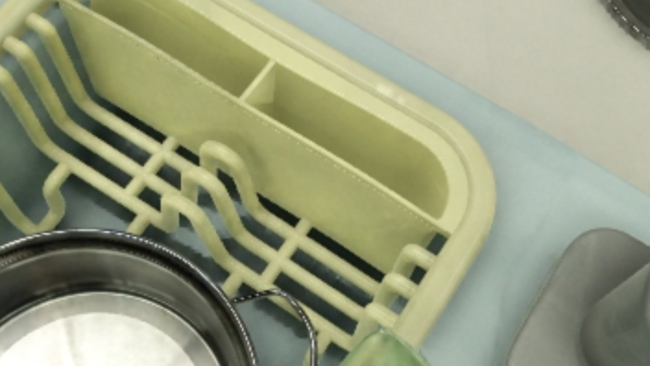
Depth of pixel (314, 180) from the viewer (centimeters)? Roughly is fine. 24 cm
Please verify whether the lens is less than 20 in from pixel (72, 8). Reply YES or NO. YES
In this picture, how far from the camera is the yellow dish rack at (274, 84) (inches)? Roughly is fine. 10 in
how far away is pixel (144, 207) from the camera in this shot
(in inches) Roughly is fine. 10 in
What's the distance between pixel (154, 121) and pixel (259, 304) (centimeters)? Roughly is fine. 7 cm
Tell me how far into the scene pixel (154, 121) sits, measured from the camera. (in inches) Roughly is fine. 11 in
